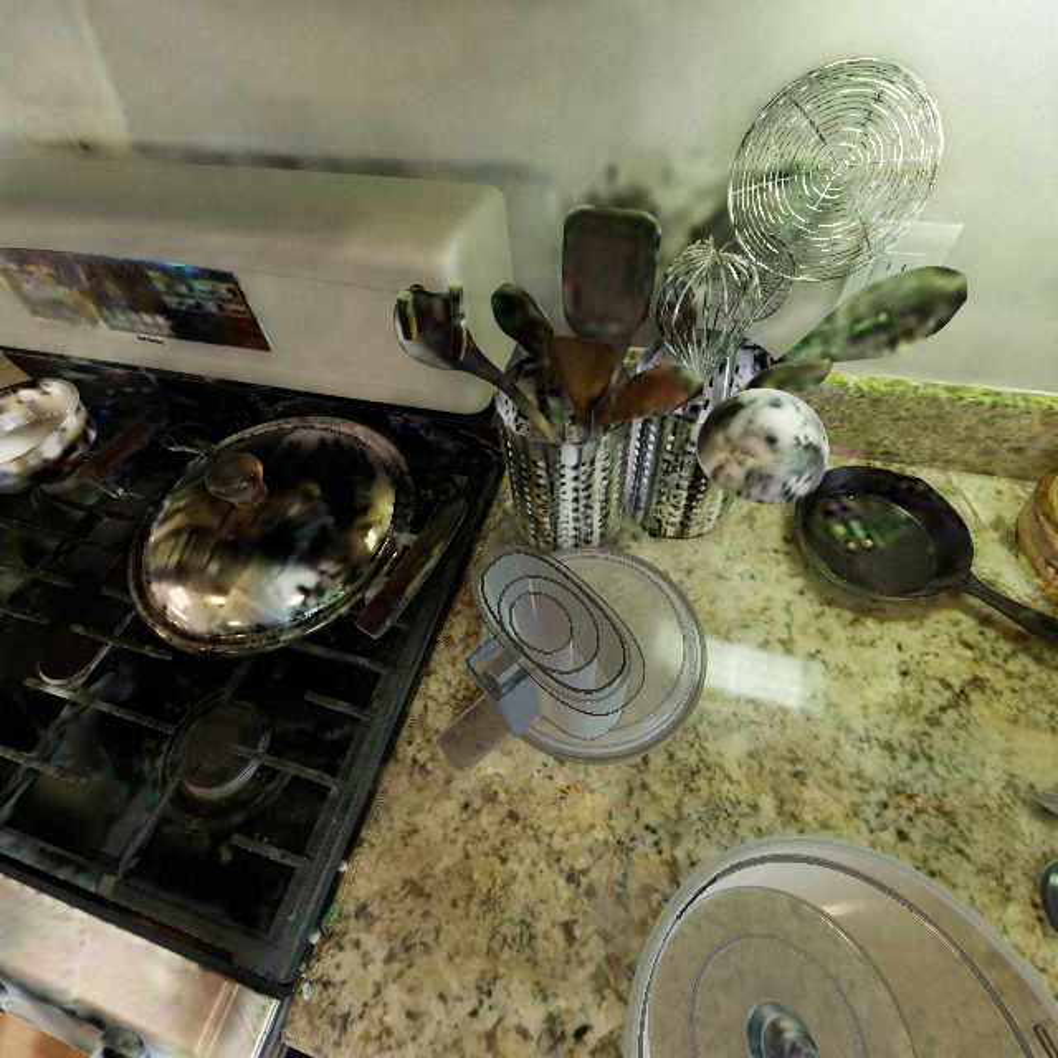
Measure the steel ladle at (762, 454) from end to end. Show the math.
Actual span ≈ 7.7 cm
Edge pixels: (762, 388), (762, 504)
Apparent span = 504 − 388 = 116 px
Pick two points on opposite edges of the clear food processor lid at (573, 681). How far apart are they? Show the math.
Actual span ≈ 20.0 cm
Edge pixels: (569, 761), (581, 547)
Apparent span = √((581 − 569)² + (761 − 547)²) = 214 px
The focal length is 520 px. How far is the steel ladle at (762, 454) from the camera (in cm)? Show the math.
Distance = focal length × actual span / apparent span = 520 × 7.7 / 116 = 34.5 cm
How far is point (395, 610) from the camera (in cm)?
40.3
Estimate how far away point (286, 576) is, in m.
0.441
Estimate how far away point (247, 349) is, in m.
0.544
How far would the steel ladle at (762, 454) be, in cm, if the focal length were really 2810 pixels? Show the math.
Distance = focal length × actual span / apparent span = 2810 × 7.7 / 116 = 186.5 cm
